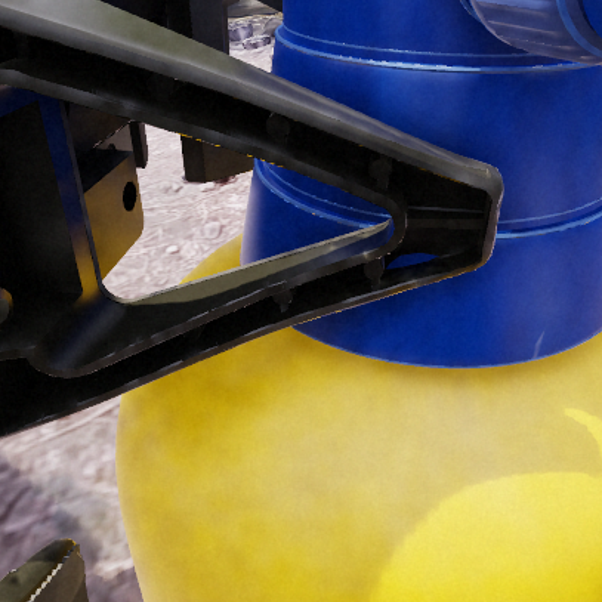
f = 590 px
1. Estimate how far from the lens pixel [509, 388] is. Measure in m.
0.092 meters
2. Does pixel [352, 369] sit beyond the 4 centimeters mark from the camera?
Yep
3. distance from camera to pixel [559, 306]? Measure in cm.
8.7 centimeters
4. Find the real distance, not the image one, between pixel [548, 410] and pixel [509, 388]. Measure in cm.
0.7 centimeters
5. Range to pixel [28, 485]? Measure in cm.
33.1 centimeters
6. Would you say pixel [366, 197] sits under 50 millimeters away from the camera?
Nope
